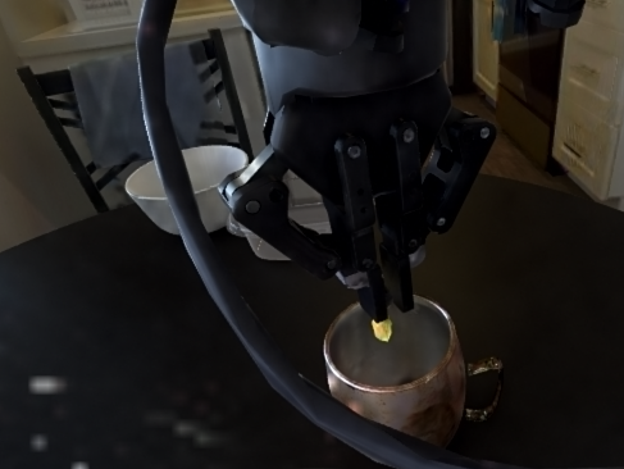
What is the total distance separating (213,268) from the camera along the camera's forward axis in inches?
2.68

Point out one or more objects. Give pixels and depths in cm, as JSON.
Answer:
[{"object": "chair", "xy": [50, 87], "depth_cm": 120.6}]

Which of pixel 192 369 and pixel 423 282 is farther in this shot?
pixel 423 282

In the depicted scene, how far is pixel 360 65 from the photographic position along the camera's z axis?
0.162 m

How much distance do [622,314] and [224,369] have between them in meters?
0.370

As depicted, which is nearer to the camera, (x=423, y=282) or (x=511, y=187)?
(x=423, y=282)

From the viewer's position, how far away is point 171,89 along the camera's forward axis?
1.305 metres

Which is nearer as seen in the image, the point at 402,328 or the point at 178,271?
the point at 402,328

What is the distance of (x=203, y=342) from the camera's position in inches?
19.20

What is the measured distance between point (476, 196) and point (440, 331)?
0.339 meters

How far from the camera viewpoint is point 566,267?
47.0cm

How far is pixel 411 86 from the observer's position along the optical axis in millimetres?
199

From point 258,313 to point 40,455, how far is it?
213 millimetres

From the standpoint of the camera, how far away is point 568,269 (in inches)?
18.37

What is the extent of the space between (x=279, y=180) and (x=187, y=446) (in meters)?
0.279

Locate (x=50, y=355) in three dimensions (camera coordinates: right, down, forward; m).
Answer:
(-0.260, 0.125, 0.519)

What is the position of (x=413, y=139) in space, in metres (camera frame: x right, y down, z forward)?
(0.043, -0.040, 0.202)

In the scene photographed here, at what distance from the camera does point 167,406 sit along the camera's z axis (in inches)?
16.74
